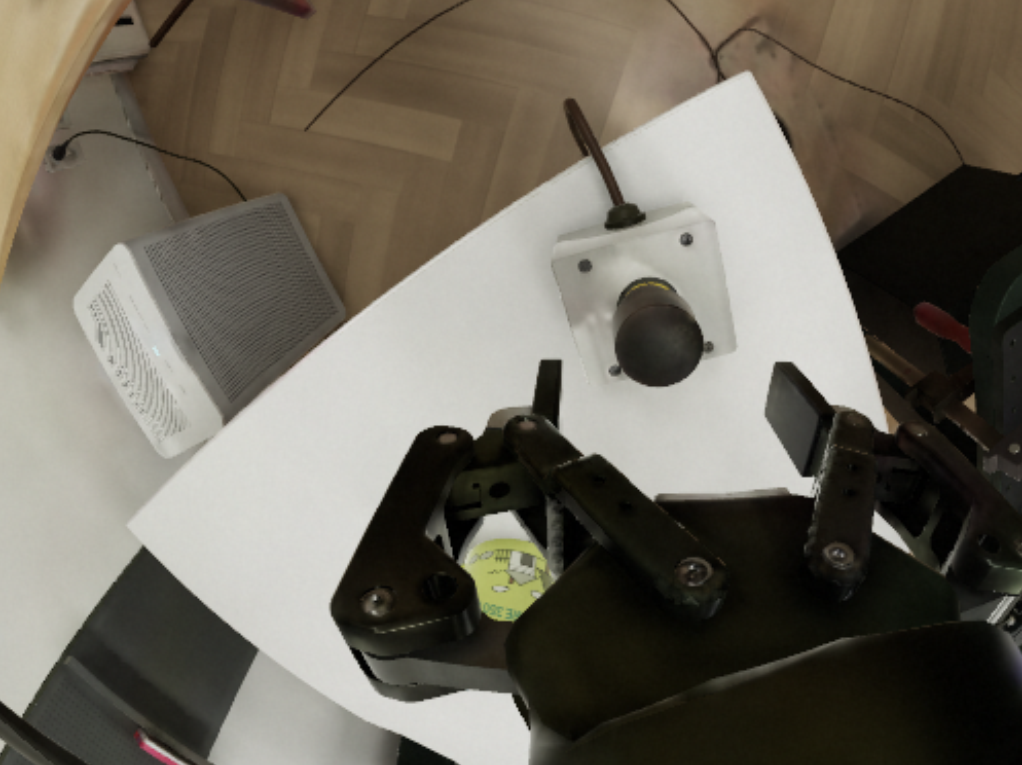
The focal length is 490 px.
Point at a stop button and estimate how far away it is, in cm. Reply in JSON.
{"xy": [638, 299], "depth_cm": 19.7}
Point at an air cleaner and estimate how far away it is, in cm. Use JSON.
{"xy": [202, 342], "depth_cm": 63.2}
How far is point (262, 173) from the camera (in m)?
0.941
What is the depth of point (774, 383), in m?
0.154
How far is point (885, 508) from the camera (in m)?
0.112
